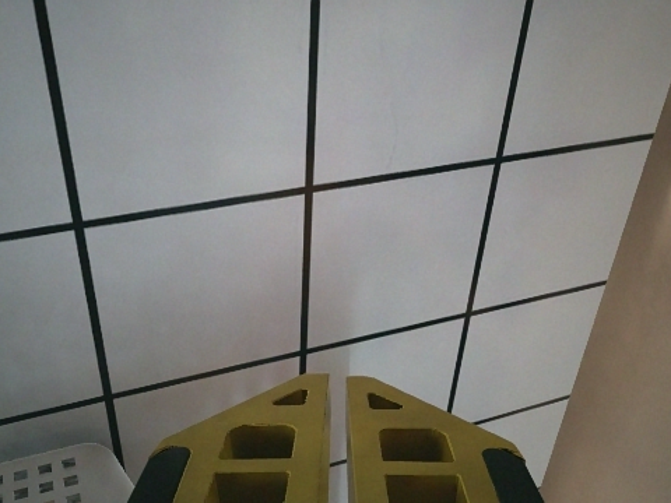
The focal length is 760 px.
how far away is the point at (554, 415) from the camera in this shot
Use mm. 529mm
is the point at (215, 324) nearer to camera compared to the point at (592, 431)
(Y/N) Y
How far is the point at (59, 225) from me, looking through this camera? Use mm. 307mm
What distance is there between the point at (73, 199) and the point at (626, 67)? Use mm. 268mm
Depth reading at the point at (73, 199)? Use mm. 303mm
